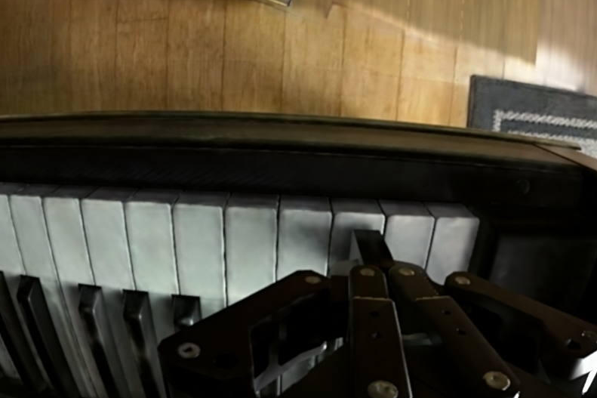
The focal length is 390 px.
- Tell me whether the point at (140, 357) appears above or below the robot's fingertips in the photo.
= below
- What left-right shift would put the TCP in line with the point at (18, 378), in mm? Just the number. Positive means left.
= 235
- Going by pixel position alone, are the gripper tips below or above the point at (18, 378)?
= above
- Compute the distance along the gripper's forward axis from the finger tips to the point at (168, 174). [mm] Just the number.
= 20
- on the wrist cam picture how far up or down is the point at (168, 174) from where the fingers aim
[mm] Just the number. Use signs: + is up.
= 31
